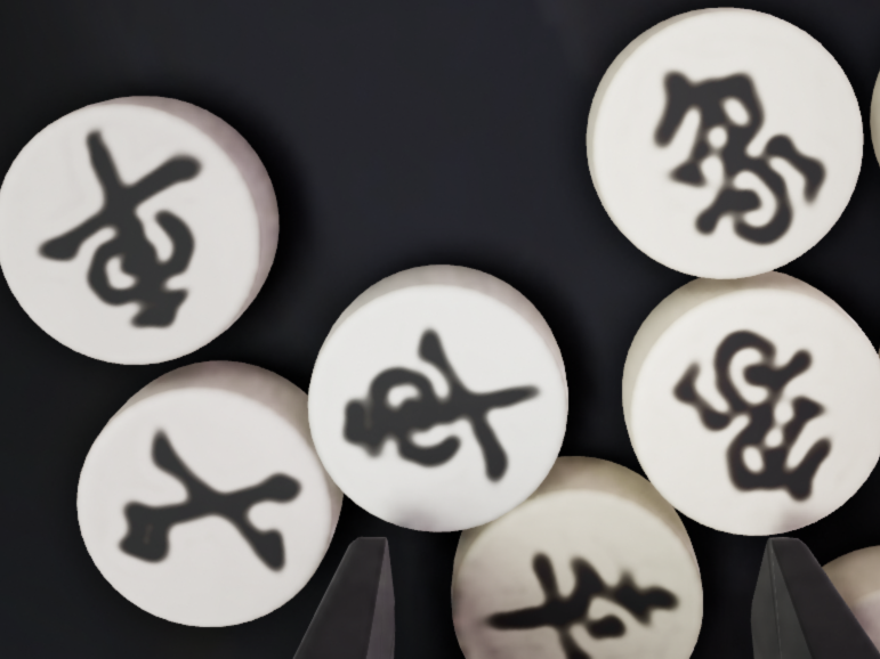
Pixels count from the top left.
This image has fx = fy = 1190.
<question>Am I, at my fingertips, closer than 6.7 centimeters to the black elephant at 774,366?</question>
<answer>yes</answer>
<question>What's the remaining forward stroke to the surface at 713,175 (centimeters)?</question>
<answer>Roughly 2.3 centimeters.</answer>
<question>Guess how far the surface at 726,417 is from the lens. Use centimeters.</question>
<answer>The depth is 12.0 centimeters.</answer>
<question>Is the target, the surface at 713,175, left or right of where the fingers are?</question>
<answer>For the surface at 713,175, it's right.</answer>
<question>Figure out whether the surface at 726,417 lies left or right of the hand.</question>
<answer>Right, judging by the image.</answer>
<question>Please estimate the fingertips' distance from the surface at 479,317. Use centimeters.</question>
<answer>Looks like 2.7 centimeters.</answer>
